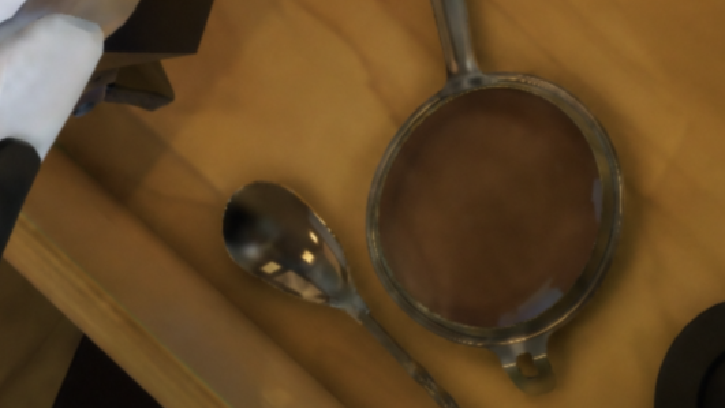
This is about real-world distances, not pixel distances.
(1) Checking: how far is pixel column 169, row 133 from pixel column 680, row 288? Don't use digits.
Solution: one hundred sixty millimetres
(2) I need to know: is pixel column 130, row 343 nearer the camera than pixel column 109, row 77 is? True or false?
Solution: false
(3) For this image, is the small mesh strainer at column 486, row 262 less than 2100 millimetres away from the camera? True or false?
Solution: true
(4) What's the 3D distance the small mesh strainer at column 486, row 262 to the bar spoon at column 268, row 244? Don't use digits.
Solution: seventy-three millimetres
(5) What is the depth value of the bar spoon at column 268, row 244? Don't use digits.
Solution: one thousand one hundred fifty-three millimetres
